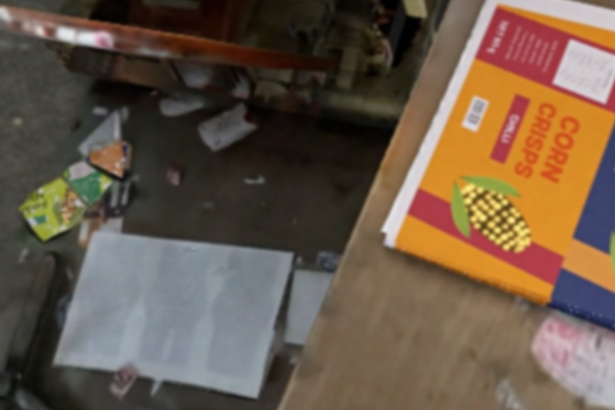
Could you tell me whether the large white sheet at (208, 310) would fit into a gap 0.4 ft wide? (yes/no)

no

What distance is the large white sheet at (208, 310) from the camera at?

5.0 ft

